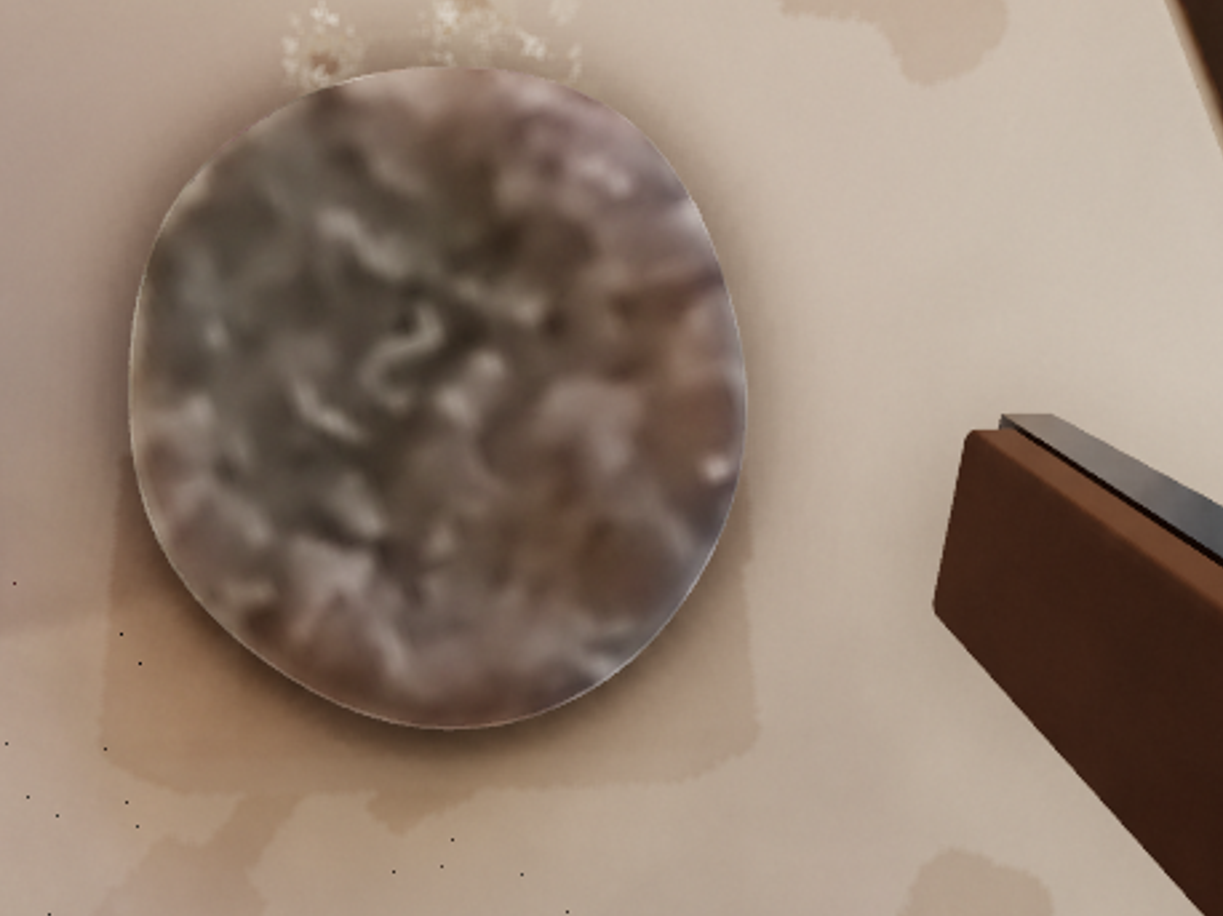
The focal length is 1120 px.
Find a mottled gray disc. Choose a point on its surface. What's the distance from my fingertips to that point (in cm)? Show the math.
Where the fingertips would meet: at (449, 527), depth ≈ 8.3 cm
Mottled gray disc: at (439, 252), depth ≈ 11.0 cm
Forward = object depth - fingertip depth = 11.0 - 8.3 = 2.7 cm
Right of the fingertips ≈ -0.1 cm
Down from the fingertips ≈ -2.8 cm
Straight-line distance = sqrt(forward^2 + right^2 + down^2) = sqrt(2.7^2 + (-0.1)^2 + (-2.8)^2) = 3.9 cm
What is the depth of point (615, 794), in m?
0.123
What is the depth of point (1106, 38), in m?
0.120
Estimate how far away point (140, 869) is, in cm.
12.1
